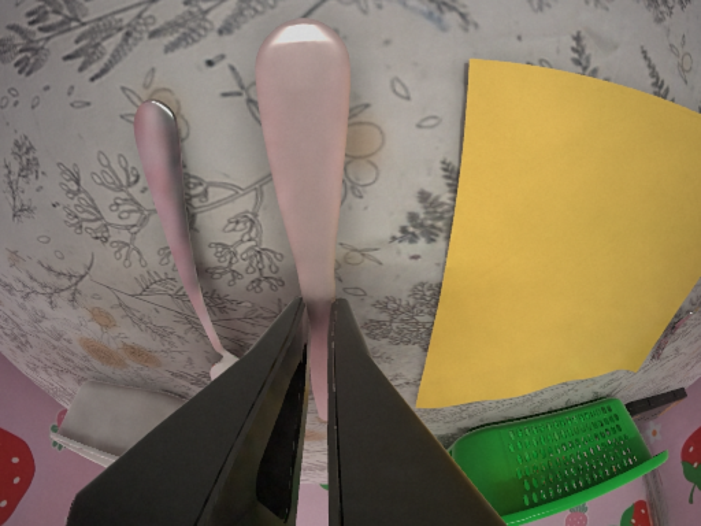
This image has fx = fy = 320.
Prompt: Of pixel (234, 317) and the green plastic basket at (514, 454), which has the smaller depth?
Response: pixel (234, 317)

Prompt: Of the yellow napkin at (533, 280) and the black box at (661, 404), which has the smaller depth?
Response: the yellow napkin

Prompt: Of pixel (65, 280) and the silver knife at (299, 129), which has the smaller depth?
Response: the silver knife at (299, 129)

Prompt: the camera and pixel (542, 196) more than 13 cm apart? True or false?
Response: false

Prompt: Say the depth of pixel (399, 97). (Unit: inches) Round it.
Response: 3 in

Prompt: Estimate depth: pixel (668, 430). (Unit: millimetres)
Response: 417 mm

